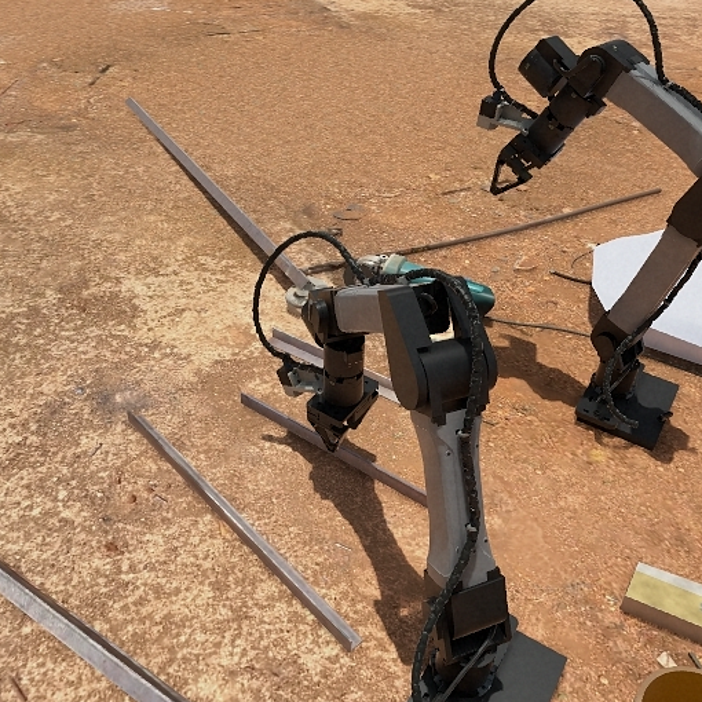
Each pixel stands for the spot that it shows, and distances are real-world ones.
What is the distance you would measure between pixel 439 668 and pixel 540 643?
14.5 cm

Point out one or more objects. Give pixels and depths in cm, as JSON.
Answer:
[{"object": "long grey metal bar", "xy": [197, 171], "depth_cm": 186.8}, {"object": "long thin brown rod", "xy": [625, 198], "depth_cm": 193.8}]

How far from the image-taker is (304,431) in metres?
1.17

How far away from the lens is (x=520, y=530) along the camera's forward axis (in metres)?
1.06

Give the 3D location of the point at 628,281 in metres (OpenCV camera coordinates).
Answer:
(0.549, -0.138, 1.470)

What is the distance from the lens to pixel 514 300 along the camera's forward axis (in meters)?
1.54

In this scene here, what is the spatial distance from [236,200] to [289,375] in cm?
86.2

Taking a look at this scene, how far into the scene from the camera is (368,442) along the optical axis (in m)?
1.19

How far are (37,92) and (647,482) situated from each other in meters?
2.14

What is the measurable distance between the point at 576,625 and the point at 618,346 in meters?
0.47

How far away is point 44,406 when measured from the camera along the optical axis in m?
1.20

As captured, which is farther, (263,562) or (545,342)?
(545,342)

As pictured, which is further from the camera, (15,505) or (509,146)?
(509,146)

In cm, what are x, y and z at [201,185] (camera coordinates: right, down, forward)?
(-38.3, -42.5, 188.3)

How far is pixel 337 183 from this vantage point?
1936 millimetres

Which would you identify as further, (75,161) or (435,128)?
(435,128)

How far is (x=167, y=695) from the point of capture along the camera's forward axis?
82.6 cm

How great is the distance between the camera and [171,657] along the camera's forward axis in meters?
0.88
